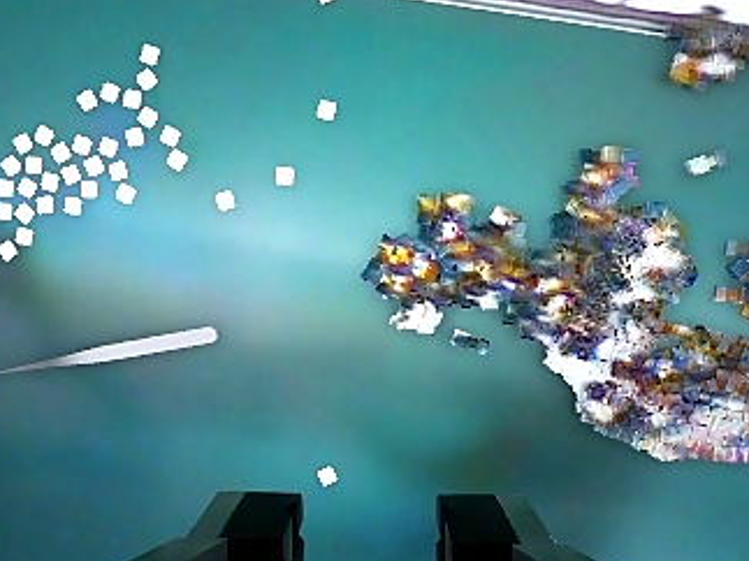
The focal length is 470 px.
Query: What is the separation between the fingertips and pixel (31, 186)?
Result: roughly 29.0 cm
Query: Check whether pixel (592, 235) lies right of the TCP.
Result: yes
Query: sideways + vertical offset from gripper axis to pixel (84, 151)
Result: Go 16.8 cm left and 11.2 cm up.
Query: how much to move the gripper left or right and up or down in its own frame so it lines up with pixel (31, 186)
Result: Shift 20.1 cm left and 9.3 cm up.
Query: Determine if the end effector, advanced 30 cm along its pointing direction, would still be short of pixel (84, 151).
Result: no
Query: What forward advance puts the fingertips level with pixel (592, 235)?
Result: It's 18.6 cm.
